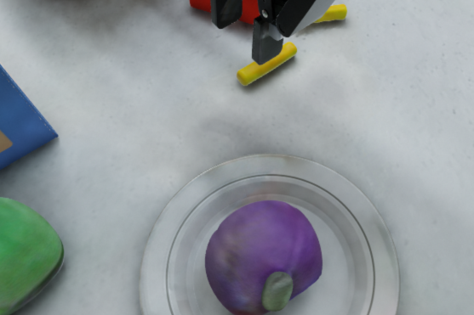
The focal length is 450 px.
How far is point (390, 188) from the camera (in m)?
0.328
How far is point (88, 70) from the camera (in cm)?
36.2
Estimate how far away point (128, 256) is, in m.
0.294
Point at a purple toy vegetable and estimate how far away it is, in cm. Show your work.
Position in the image: (283, 241)
Endpoints: (215, 295), (307, 219)
Apparent size = sqrt((307 - 215)^2 + (295 - 219)^2) = 119 px
Real size ≈ 6.5 cm
Depth = focal length * real size / apparent size = 450 * 6.5 / 119 = 24.6 cm
